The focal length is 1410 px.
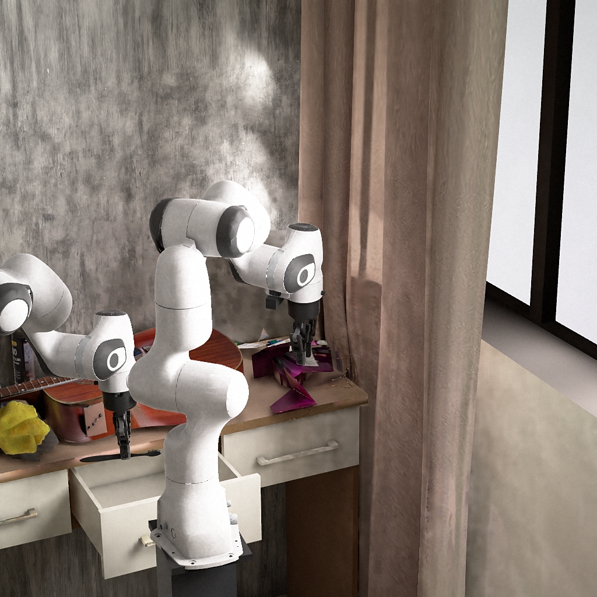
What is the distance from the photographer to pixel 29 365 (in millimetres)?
3632

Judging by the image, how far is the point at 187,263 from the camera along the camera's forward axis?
2.728 metres

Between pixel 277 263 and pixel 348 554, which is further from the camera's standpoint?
pixel 348 554

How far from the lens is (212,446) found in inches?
113.58

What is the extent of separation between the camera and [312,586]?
13.437ft

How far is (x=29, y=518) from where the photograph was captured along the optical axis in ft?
10.817

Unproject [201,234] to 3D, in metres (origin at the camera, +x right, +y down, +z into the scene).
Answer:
(-0.189, -0.126, 2.759)

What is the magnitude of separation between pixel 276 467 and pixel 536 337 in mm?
797

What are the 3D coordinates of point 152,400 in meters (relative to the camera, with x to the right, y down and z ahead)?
(-0.295, 0.206, 2.853)

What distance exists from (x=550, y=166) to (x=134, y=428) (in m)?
1.165

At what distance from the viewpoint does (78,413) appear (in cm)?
333.6

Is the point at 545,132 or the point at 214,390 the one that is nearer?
the point at 214,390

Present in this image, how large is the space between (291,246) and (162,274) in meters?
0.485

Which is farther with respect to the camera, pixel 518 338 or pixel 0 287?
pixel 518 338

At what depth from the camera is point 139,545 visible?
10.525 feet

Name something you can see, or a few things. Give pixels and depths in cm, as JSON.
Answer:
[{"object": "yellow cloth", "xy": [27, 434], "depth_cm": 334.0}, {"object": "purple cardboard packaging", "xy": [281, 360], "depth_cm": 371.9}, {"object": "desk drawer", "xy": [28, 498], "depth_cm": 331.1}]

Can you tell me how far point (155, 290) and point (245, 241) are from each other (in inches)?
7.92

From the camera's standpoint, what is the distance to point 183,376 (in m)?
2.823
